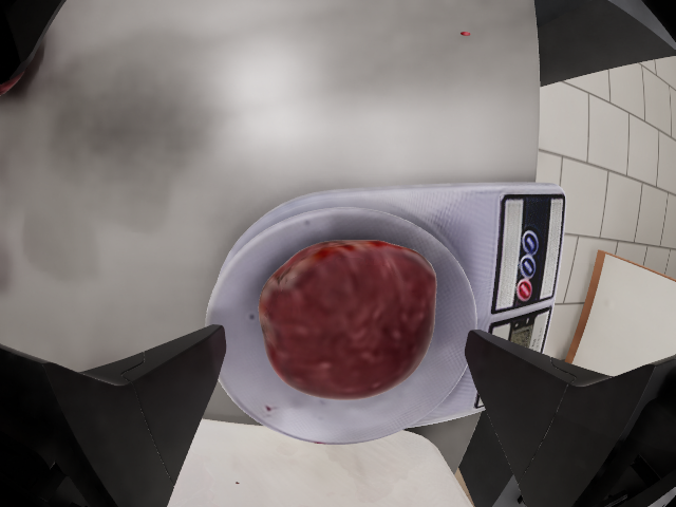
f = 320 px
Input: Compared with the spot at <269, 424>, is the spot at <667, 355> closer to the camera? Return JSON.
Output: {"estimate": false}
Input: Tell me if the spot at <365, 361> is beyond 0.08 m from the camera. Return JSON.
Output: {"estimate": true}
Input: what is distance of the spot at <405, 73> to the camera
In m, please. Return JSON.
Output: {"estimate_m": 0.155}
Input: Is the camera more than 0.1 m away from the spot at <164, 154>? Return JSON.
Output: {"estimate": true}
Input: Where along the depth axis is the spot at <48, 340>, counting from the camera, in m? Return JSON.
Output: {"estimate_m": 0.187}
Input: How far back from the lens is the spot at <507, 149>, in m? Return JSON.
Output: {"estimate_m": 0.168}
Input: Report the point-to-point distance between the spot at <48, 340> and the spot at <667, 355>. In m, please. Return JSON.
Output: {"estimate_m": 1.465}
